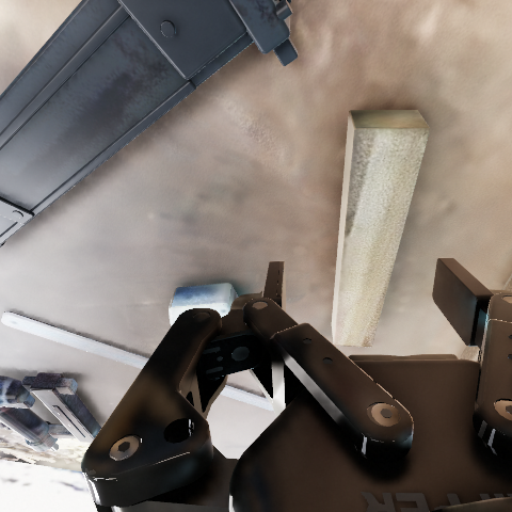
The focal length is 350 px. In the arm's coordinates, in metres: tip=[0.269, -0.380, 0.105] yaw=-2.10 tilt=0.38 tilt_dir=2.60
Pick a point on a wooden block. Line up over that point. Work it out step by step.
Wooden block: pixel (358, 299)
Going straight down, the gripper lands at: (337, 159)
Offset right in the image ≈ 0.024 m
Offset up in the image ≈ -0.122 m
Image right, in the arm's axes = (cos(yaw), sin(yaw)) = (cos(-2.10), sin(-2.10)) = (-0.505, -0.863)
Image up, in the arm's axes = (-sin(yaw), cos(yaw)) = (0.863, -0.505)
Move = offset right * image right + offset up * image up = 0.024 * (-0.505, -0.863) + (-0.122) * (0.863, -0.505) = (-0.117, 0.041) m
Target = tip + move = (0.269, -0.380) + (-0.117, 0.041) = (0.152, -0.339) m
Length of the move = sqrt((-0.117)^2 + 0.041^2) = 0.124 m
Lined up before moving (within 0.02 m)? 0.124 >= 0.02, so no
